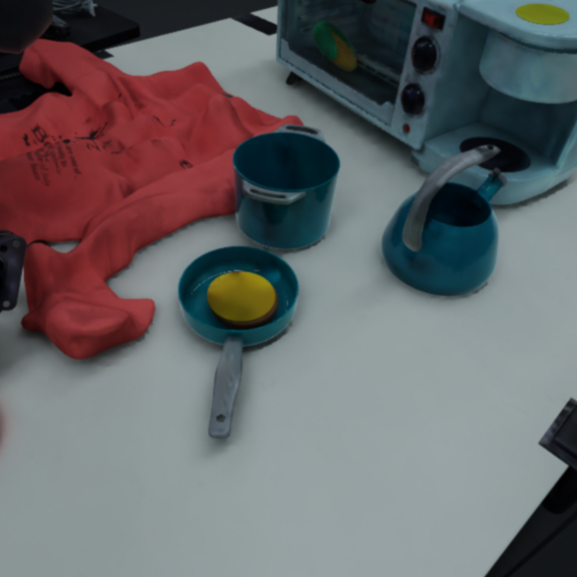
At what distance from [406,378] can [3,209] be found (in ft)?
1.416

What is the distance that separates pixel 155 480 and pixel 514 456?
284 millimetres

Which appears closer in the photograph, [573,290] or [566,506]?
[566,506]

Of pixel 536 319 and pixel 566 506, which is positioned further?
pixel 536 319

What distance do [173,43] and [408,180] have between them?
0.537 m

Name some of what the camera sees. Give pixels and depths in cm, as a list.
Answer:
- red sweatshirt (59, 185): 58.3 cm
- teal pot (283, 215): 53.9 cm
- yellow disc (223, 292): 50.6 cm
- teal frying pan (274, 271): 54.1 cm
- teal kettle (457, 218): 61.1 cm

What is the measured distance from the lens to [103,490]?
38.5cm

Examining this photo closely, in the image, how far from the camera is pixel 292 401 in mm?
447

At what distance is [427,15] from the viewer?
58.2 centimetres

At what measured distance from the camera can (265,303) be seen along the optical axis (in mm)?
499

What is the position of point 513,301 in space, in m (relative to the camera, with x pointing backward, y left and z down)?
(-0.544, -0.234, 0.013)

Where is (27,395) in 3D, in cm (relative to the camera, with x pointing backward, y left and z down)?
(-43.7, 21.8, 8.9)

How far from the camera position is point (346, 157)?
717 mm

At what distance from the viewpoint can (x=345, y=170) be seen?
695 mm

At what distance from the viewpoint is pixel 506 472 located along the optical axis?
41.1 cm

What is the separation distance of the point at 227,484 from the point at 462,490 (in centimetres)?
18.0

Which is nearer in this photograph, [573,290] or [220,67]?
[573,290]

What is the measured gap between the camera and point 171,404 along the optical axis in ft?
1.439
